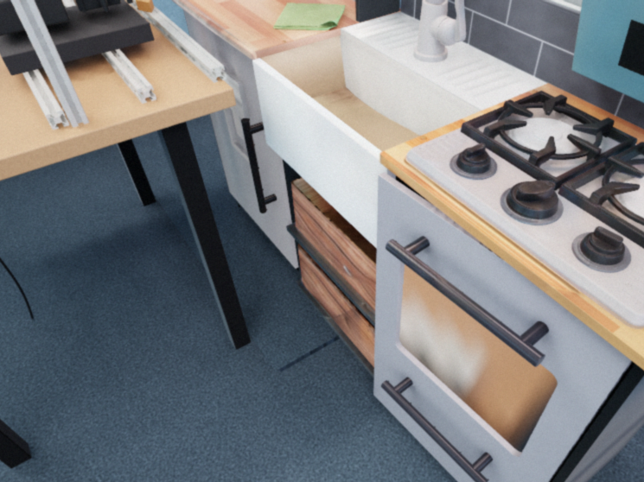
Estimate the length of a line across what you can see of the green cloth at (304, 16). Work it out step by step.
Real size ≈ 10.7 cm
Edge pixels: (279, 16), (340, 17)
Apparent size = sqrt((340 - 279)^2 + (17 - 16)^2) = 61 px
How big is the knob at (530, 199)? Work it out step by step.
Real size ≈ 4.9 cm
Edge pixels: (505, 199), (558, 199)
Apparent size = 558 - 505 = 53 px
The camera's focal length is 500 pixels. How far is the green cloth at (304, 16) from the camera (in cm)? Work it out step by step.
Distance from the camera = focal length * real size / apparent size = 500 * 10.7 / 61 = 87.7 cm
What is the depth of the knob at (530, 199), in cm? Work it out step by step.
Distance from the camera = focal length * real size / apparent size = 500 * 4.9 / 53 = 46.2 cm
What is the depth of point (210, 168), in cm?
150.8
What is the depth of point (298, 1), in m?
0.921
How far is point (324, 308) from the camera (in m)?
1.102
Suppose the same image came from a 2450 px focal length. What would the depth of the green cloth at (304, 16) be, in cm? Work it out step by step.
Distance from the camera = focal length * real size / apparent size = 2450 * 10.7 / 61 = 429.8 cm
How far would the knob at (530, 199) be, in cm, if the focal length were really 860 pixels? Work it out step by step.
Distance from the camera = focal length * real size / apparent size = 860 * 4.9 / 53 = 79.5 cm
